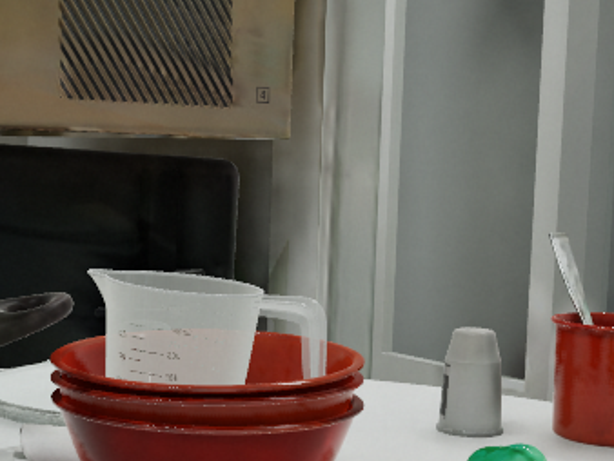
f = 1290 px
**Question:** If you stretched a string from the clear measuring cup seen at (160, 325) straight to the grey shaker seen at (476, 360), how long would it be, in feet? A rough figure will do.
**Answer:** approximately 1 foot

**Question:** If you stretched a string from the stacked red bowls seen at (251, 418) straight to the spot at pixel (122, 200), how long would it be, in feet? A rough figure will do.
**Answer:** approximately 2 feet

**Question:** If you stretched a string from the spot at pixel (40, 155) straight to the spot at pixel (280, 438), how long would it be, in feet? A rough figure will do.
**Answer:** approximately 2 feet

**Question:** What's the range from the camera to the clear measuring cup seen at (160, 325), in feet? A rough figure will do.
**Answer:** approximately 2 feet

